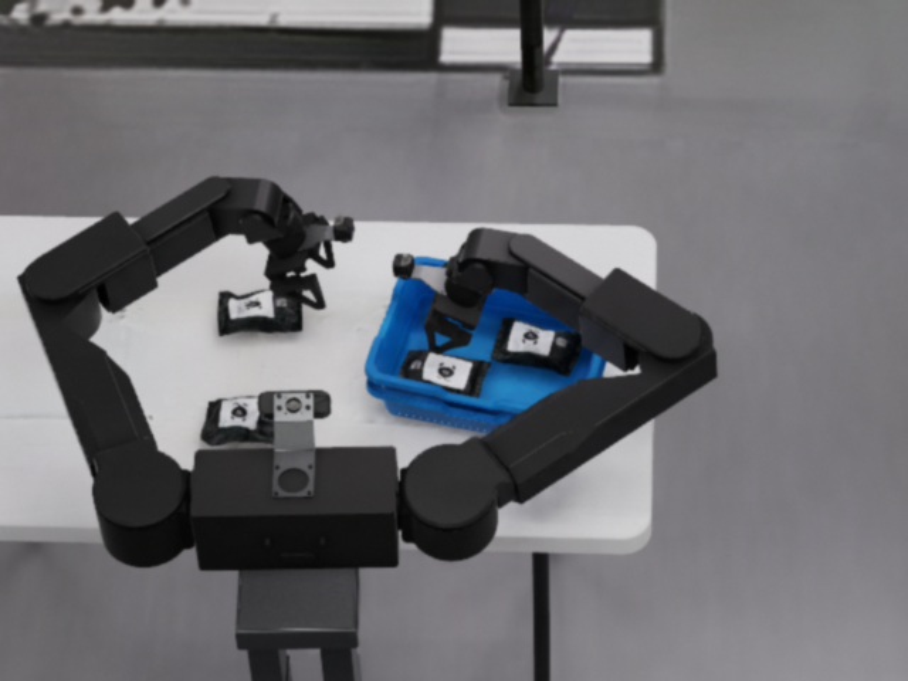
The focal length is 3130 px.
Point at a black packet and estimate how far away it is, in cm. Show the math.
Pixel: (248, 318)
Edge pixels: (217, 313), (302, 310)
Size in the image = √((302 - 217)² + (313 - 310)²) = 85 px
True size ≈ 12.5 cm
Distance = focal length · true size / size in the image = 3130 · 12.5 / 85 = 460.3 cm
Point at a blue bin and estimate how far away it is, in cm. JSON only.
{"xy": [485, 424], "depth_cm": 440.6}
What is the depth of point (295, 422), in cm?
402.0
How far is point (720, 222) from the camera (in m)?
5.69
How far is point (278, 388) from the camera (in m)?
4.51
